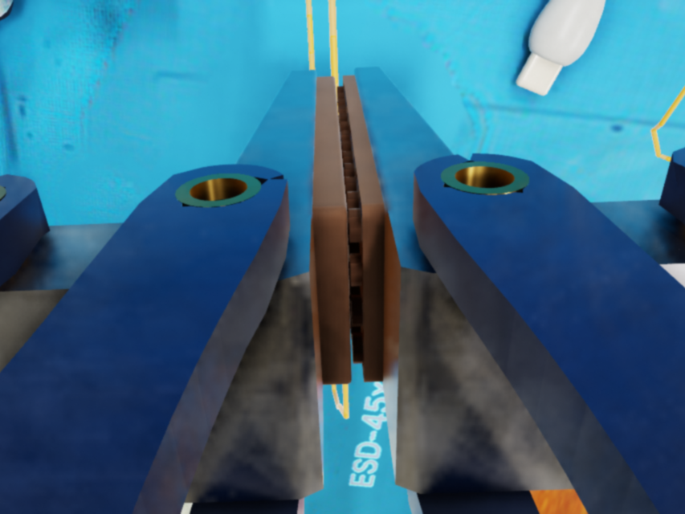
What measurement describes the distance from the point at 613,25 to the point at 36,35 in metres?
0.138

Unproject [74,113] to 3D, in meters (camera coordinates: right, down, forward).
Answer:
(-0.069, -0.037, 0.145)

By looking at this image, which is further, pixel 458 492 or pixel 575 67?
pixel 575 67

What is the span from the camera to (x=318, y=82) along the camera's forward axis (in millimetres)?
91

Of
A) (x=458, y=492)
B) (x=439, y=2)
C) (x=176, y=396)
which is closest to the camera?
(x=176, y=396)

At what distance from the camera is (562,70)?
5.64 inches

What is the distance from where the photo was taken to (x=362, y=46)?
139 mm

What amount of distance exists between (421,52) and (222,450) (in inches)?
4.66

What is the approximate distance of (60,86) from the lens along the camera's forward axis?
141mm

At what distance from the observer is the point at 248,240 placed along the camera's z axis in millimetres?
33

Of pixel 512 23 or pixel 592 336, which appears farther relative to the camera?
pixel 512 23

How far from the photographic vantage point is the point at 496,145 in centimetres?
15.2

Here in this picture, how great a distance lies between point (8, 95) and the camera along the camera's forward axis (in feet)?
0.466

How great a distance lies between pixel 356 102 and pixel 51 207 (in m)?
0.113

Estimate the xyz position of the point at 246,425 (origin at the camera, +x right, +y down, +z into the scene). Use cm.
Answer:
(-0.7, 1.3, 4.4)

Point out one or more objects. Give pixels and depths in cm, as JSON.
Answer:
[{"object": "white charging lead plug", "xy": [562, 28], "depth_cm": 13.0}, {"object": "thin yellow cord", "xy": [667, 113], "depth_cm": 14.5}]

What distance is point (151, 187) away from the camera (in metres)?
0.155

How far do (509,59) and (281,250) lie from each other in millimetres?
123
